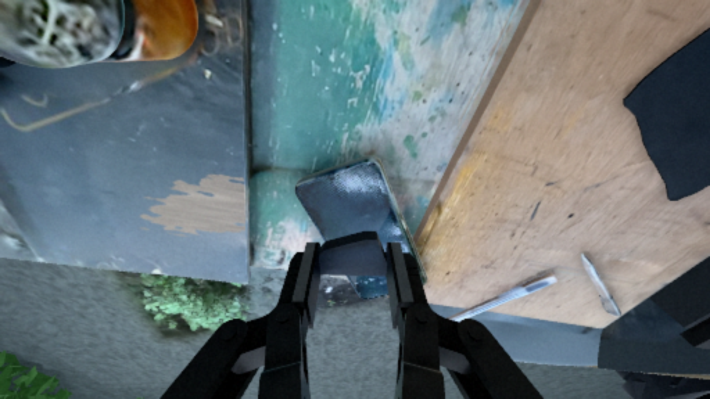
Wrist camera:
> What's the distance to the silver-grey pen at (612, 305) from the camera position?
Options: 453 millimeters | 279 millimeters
279 millimeters
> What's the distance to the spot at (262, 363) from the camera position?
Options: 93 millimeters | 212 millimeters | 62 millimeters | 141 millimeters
93 millimeters
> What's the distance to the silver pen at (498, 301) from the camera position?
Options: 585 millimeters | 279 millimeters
279 millimeters
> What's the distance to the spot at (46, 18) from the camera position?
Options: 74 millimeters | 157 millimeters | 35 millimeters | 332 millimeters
74 millimeters
